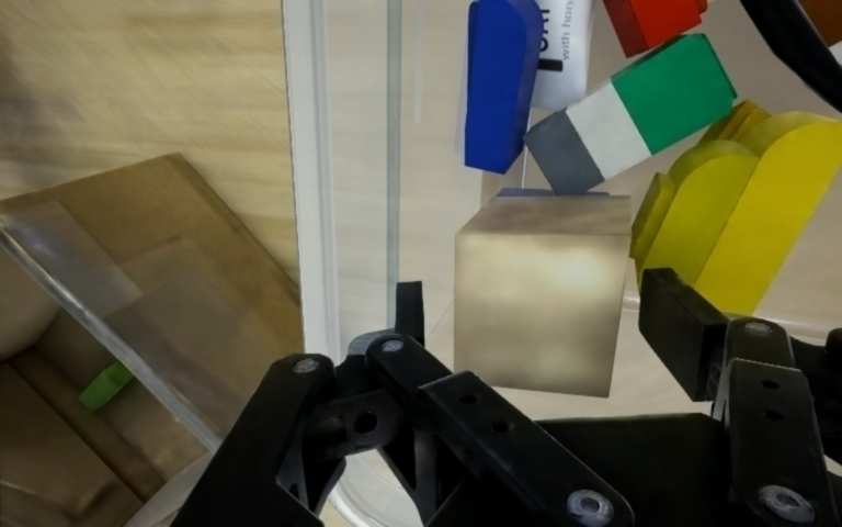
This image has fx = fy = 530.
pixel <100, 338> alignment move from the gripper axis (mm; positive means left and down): (169, 44)
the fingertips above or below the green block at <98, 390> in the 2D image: above
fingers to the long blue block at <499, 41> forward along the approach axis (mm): 60
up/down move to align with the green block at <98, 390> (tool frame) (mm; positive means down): 163
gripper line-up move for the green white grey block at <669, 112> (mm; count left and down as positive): (-57, -47)
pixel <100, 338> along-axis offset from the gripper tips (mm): 44
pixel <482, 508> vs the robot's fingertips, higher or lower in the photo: lower
